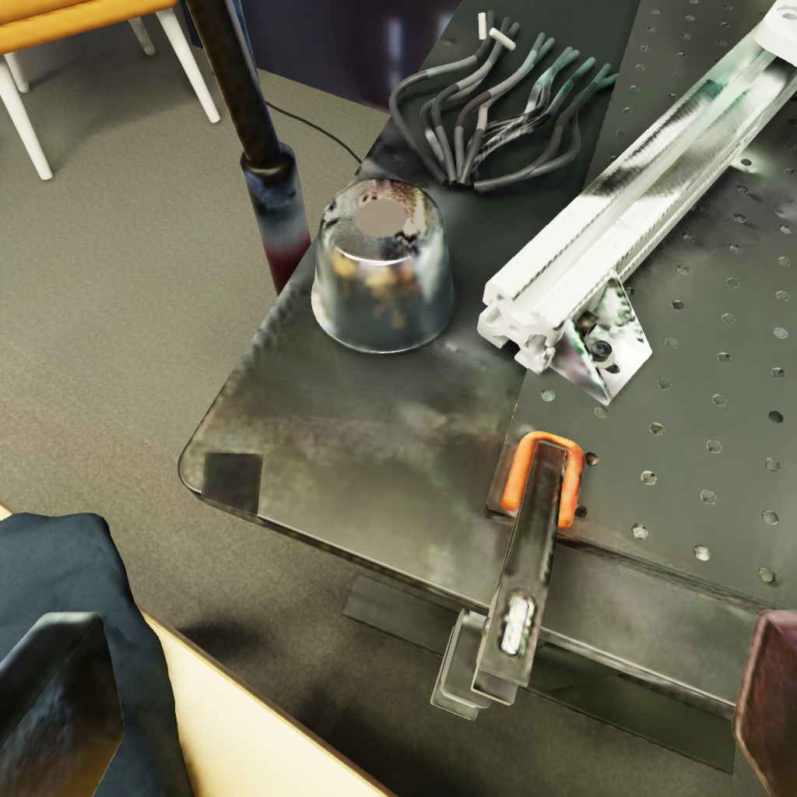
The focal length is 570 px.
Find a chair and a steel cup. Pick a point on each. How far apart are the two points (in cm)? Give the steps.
Chair: pixel (71, 19), depth ≈ 125.6 cm
Steel cup: pixel (384, 269), depth ≈ 25.7 cm
Gap across the image ≈ 104.8 cm
Depth gap = 125.6 - 25.7 = 99.9 cm
Total distance = √(gap across the image² + depth gap²) = √(104.8² + 99.9²) = 144.8 cm
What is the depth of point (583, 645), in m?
0.230
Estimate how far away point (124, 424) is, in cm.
114.2
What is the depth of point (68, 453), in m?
1.110
